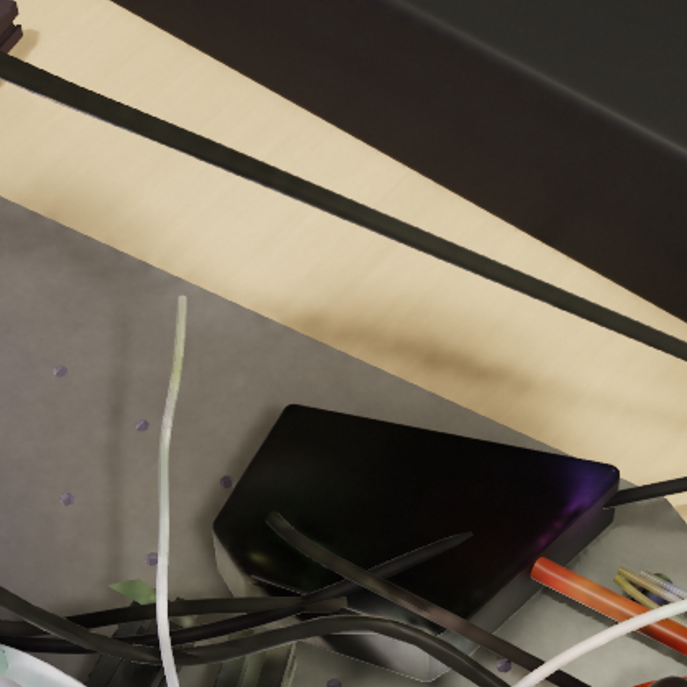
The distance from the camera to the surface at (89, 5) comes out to 92 cm.
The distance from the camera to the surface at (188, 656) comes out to 64 cm.
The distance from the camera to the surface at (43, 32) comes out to 91 cm.
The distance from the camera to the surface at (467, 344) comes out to 81 cm.
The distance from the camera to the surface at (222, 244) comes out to 84 cm.
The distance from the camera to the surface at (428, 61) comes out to 80 cm.
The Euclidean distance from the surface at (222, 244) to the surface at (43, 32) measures 14 cm.
